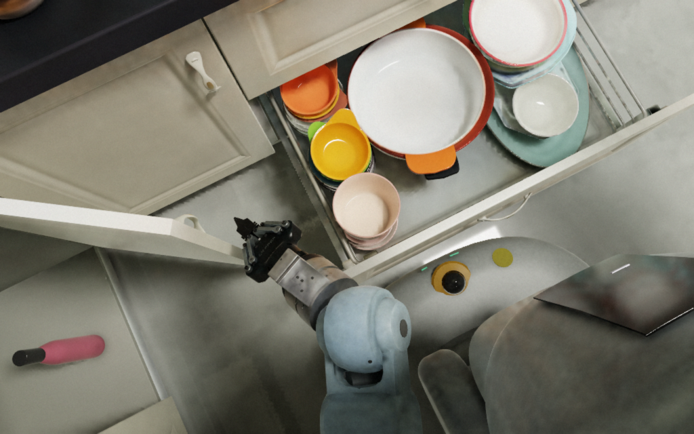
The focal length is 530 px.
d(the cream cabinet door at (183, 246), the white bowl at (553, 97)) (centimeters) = 77
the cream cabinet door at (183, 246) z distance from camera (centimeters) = 72
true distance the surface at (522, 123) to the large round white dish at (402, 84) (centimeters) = 25
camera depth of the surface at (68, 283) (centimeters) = 113
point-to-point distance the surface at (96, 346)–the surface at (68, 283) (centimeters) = 16
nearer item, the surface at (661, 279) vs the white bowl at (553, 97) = surface at (661, 279)
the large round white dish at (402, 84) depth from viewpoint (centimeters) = 104
